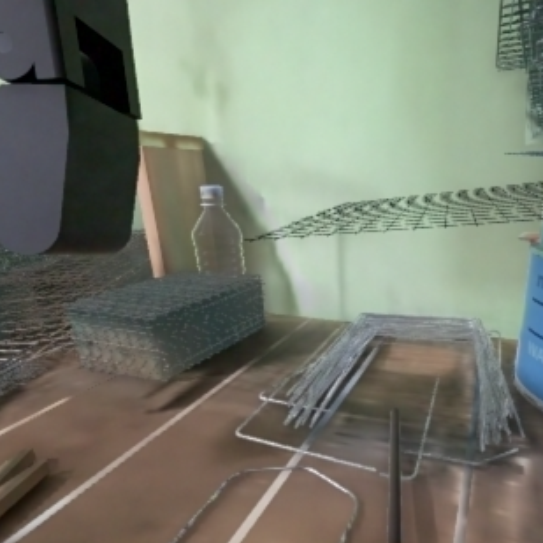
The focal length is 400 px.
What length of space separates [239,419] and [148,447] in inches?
2.08

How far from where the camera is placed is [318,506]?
0.598 ft

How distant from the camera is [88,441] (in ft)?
0.883

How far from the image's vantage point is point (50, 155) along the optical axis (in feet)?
0.531

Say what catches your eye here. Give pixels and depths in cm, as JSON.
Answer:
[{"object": "small clear bottle", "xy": [208, 234], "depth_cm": 43.7}]

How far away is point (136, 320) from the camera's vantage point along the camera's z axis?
33.3 cm

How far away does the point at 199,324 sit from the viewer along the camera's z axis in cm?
36.1

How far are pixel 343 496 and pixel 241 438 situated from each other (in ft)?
0.266

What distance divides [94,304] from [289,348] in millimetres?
154

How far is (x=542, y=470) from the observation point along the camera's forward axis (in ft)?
0.571

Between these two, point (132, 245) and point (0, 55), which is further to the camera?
point (132, 245)

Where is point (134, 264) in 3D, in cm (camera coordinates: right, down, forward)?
(-12.7, 0.1, 47.7)

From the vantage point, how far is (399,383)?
284 mm

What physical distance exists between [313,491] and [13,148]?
18.2 cm

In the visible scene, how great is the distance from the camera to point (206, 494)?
0.674 feet

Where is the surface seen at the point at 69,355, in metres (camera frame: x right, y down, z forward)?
(-0.164, 0.082, 0.410)
